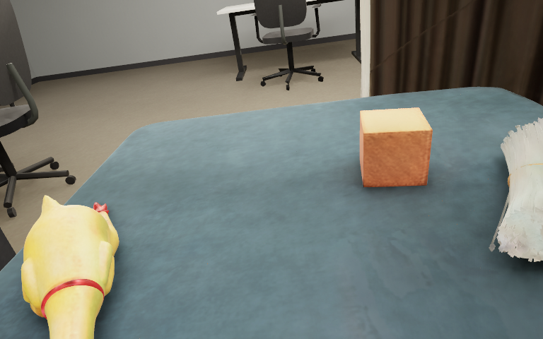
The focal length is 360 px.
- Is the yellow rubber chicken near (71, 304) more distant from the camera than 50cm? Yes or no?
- No.
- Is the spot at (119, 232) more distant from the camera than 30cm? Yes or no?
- Yes.
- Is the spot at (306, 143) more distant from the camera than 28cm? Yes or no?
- Yes.
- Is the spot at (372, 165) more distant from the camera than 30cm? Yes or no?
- Yes.
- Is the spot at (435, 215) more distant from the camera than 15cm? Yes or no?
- Yes.
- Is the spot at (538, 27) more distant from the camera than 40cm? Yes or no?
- Yes.
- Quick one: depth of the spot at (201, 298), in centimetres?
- 30.3cm.
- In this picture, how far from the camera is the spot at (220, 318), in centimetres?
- 28.2cm.
